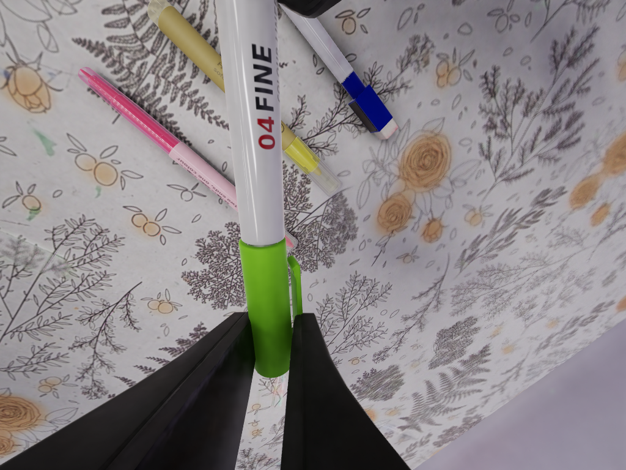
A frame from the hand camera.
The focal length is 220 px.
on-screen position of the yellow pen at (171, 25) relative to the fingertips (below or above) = above
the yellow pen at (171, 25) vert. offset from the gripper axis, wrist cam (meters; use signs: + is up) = +0.13
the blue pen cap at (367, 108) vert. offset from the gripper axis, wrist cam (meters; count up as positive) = +0.11
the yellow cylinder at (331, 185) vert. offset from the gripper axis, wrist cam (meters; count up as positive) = +0.07
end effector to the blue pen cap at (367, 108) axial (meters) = 0.06
